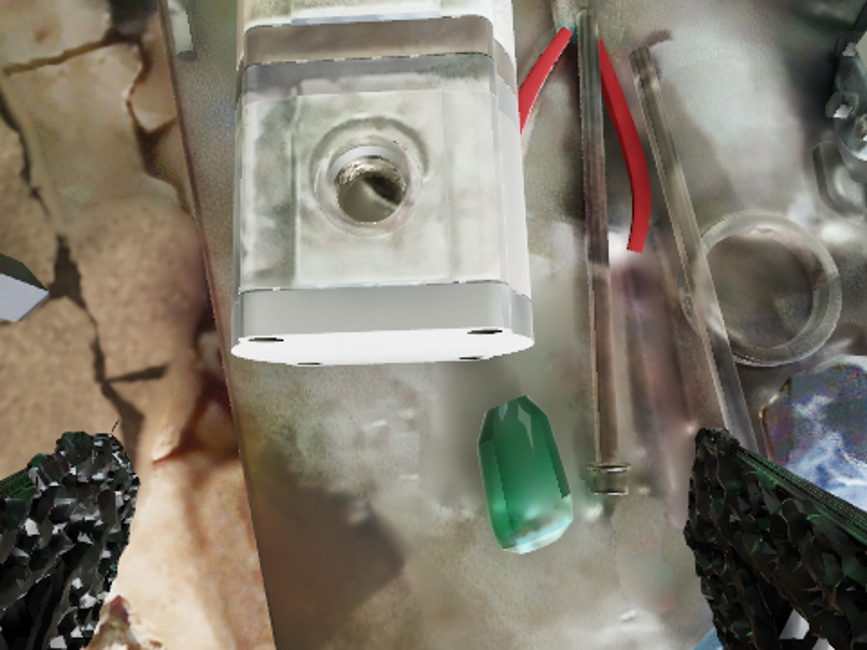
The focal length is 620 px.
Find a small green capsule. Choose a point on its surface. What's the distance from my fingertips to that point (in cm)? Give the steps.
Where the fingertips would meet: pixel (406, 463), depth ≈ 10.2 cm
Small green capsule: pixel (540, 511), depth ≈ 21.3 cm
Forward = object depth - fingertip depth = 21.3 - 10.2 = 11.1 cm
Right of the fingertips ≈ 4.5 cm
Down from the fingertips ≈ 4.2 cm
Distance = √(forward² + right² + down²) = √(11.1² + 4.5² + 4.2²) = 12.7 cm
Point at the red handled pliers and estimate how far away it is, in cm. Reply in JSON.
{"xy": [634, 147], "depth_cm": 26.3}
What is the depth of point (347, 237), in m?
0.172
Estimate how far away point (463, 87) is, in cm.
18.1
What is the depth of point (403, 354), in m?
0.222
